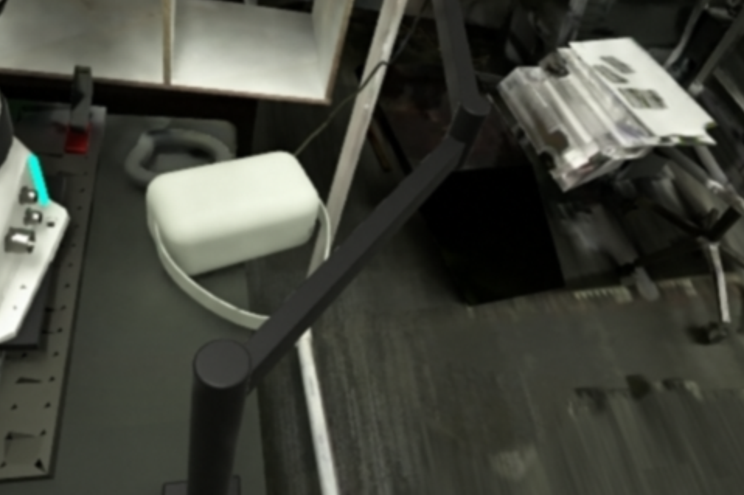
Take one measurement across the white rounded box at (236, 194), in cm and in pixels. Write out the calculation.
Physical size ≈ 17.7 cm
Edges: (164, 266), (279, 152)
Size in pixels = √((279 - 164)² + (266 - 152)²) = 162 px
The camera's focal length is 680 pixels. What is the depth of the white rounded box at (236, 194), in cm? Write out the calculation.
Depth = focal length × physical size / size in pixels = 680 × 17.7 / 162 = 74.3 cm
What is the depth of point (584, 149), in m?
1.508
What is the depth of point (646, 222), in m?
2.311
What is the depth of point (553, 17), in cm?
204.2
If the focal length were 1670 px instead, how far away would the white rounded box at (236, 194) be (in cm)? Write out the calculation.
Depth = focal length × physical size / size in pixels = 1670 × 17.7 / 162 = 182.5 cm
